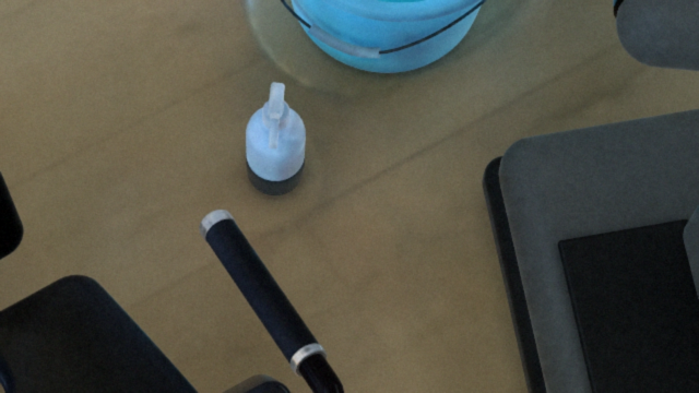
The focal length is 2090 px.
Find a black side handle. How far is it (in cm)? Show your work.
Location: (276, 323)
Edge pixels: (257, 315), (286, 296)
Size in the image = √((286 - 257)² + (315 - 296)²) = 35 px
Real size ≈ 3.0 cm
Depth = focal length · real size / size in the image = 2090 · 3.0 / 35 = 179.1 cm
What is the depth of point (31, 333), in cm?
190.0
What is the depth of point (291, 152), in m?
2.389
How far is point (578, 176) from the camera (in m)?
2.325
